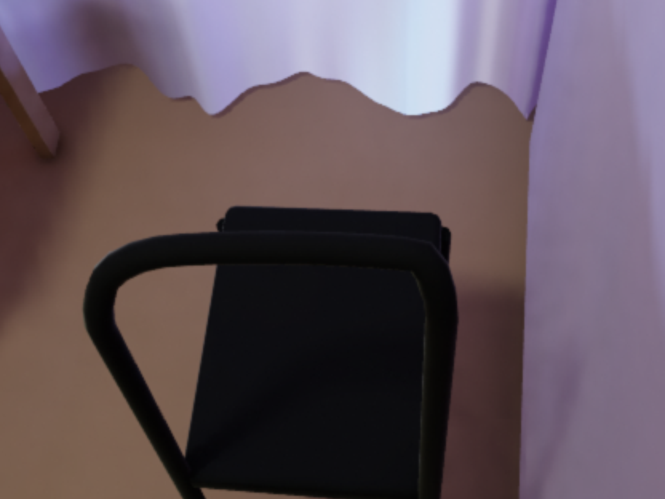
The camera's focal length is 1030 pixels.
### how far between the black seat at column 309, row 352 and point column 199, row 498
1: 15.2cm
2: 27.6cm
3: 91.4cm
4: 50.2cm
1: 15.2cm

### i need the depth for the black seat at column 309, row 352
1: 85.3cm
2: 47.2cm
1: 85.3cm

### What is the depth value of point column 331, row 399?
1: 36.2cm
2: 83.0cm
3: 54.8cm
2: 83.0cm

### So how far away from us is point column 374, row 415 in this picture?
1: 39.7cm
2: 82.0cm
2: 82.0cm

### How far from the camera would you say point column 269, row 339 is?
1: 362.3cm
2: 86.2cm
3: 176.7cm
2: 86.2cm

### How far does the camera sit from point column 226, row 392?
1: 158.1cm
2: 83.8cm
2: 83.8cm

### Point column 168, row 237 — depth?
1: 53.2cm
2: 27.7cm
1: 53.2cm

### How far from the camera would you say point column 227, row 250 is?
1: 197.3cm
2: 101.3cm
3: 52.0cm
3: 52.0cm

